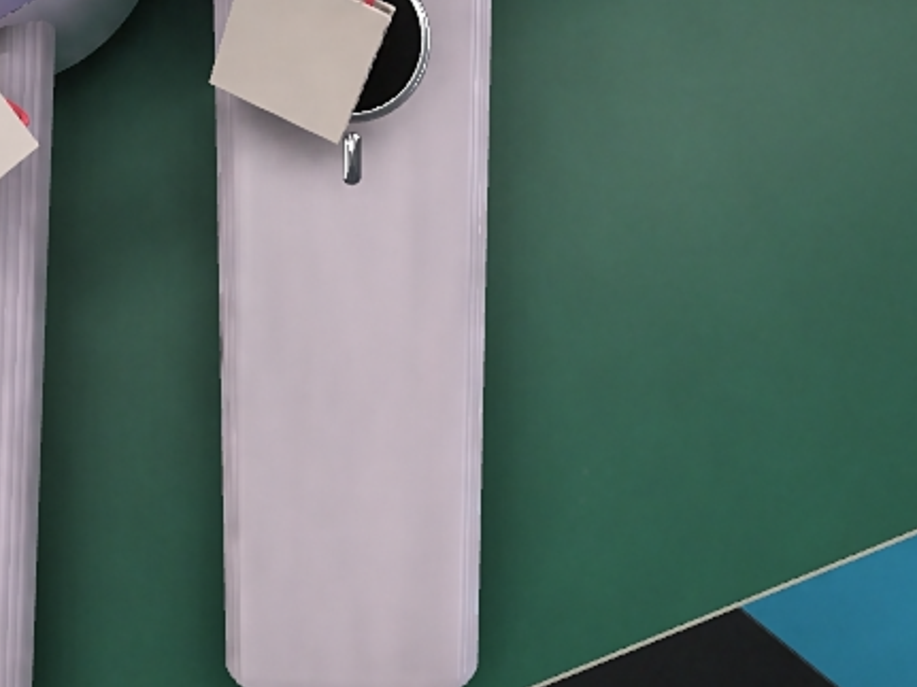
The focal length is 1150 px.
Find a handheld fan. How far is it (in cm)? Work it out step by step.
Pixel: (311, 588)
Endpoints: (221, 350), (482, 350)
Span in the image = 482 - 221 = 261 px
Actual span ≈ 4.0 cm
Distance from the camera = focal length × actual span / span in the image = 1150 × 4.0 / 261 = 17.6 cm
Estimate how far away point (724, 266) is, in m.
0.205
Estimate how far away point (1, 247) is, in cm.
17.1
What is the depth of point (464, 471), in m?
0.179
